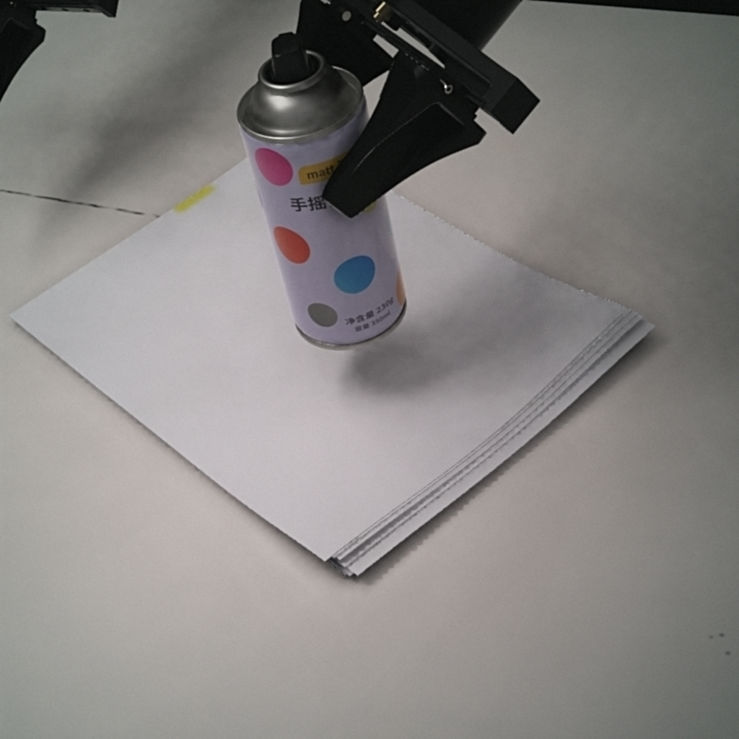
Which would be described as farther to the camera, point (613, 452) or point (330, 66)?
point (613, 452)

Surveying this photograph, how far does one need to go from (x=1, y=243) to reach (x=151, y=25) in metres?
0.253

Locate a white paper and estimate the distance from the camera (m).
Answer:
[477, 316], 0.825 m

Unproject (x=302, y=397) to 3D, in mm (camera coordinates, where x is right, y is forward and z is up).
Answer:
(-36, 806, -15)

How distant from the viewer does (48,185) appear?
3.292ft

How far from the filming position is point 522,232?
0.882 m

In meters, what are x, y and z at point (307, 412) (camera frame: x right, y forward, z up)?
(-0.033, 0.797, -0.023)

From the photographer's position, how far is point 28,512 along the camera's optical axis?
0.789 m

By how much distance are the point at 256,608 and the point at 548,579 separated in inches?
5.43

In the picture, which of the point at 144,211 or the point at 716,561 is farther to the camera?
the point at 144,211

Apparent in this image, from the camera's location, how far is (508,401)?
772 mm

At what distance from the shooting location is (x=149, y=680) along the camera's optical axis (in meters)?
0.697

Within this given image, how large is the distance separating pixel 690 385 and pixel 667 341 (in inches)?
1.38

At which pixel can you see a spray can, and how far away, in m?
[290,100], 0.676 m

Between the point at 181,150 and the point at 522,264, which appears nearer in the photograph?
the point at 522,264

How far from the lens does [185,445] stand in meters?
0.795

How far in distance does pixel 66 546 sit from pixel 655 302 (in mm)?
337

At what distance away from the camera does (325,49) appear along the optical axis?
72.7 cm

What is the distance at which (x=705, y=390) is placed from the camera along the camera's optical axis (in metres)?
0.766
